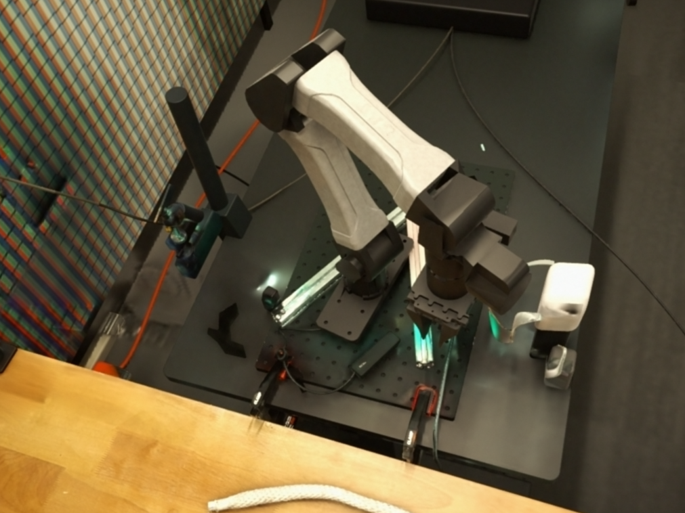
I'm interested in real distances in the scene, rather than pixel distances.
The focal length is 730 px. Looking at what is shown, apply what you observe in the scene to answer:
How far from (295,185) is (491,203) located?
58.3cm

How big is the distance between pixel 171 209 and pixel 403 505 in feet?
1.71

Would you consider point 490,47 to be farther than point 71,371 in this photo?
Yes

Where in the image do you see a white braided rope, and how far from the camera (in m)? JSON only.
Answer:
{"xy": [261, 499], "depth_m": 0.993}

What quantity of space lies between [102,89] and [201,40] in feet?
1.58

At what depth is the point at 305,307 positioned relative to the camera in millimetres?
1138

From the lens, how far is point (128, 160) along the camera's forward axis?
1900 millimetres

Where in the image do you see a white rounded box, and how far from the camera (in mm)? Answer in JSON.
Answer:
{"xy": [573, 285], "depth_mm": 908}

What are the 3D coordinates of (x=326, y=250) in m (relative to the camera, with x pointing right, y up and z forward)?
(-0.026, 0.009, 1.201)

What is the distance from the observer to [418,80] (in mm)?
1408

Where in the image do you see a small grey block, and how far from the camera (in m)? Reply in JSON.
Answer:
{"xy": [562, 375], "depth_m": 0.999}

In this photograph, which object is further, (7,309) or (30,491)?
(7,309)

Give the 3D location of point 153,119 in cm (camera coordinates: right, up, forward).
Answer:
(-50.9, 37.0, 197.8)

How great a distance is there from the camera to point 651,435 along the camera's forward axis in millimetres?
1734

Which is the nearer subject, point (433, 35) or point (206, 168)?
point (206, 168)

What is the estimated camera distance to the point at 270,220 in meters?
1.26

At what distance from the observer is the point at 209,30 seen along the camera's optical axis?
2.18 m

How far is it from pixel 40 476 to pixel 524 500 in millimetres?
683

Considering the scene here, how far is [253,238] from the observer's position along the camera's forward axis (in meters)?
1.25

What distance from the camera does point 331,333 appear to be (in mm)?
1081
